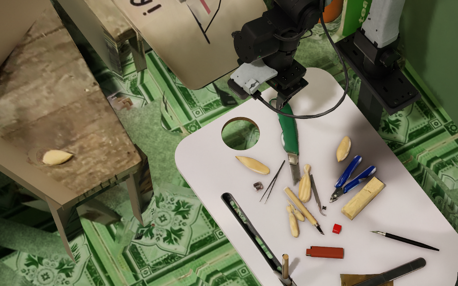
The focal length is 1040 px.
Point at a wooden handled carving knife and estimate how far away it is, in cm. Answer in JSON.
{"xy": [292, 197], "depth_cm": 207.9}
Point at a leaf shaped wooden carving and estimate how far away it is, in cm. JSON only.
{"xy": [250, 163], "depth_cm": 211.9}
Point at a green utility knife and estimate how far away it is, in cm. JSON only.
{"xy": [291, 138], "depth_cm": 214.1}
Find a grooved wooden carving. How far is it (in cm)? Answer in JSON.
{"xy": [305, 181], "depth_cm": 209.3}
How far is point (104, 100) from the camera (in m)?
2.159
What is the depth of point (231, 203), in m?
2.087
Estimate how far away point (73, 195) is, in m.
2.053
